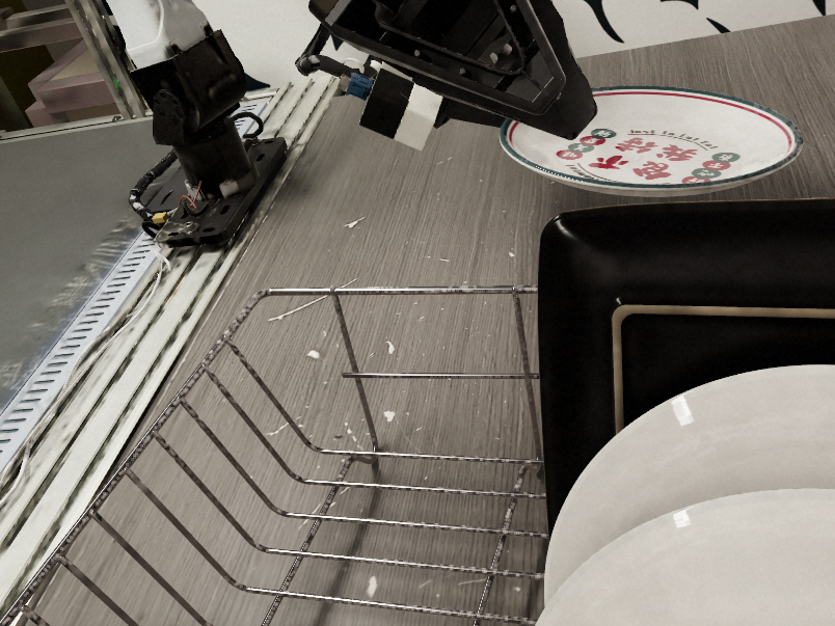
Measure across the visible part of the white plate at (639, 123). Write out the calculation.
Physical size ≈ 19.9 cm
Opposite edges: (499, 141), (802, 141)
Apparent size = 802 - 499 = 303 px
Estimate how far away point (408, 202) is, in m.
0.820
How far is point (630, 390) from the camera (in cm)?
32.4
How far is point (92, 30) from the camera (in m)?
1.102
